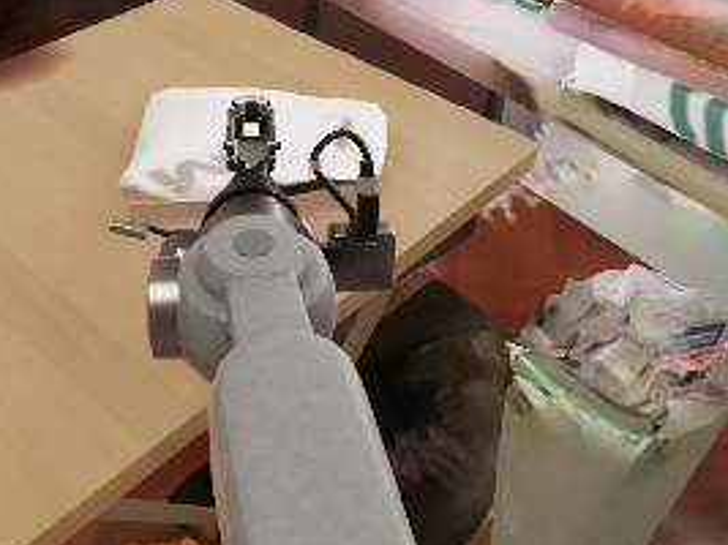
> How far away from the viewer does point (x=653, y=333) sit?
~107.3 centimeters
> How far do you reckon point (x=361, y=486) is from point (x=347, y=167)?
~47.5 centimeters
> quick q: point (x=361, y=486) under 100 centimeters from the cam?
yes
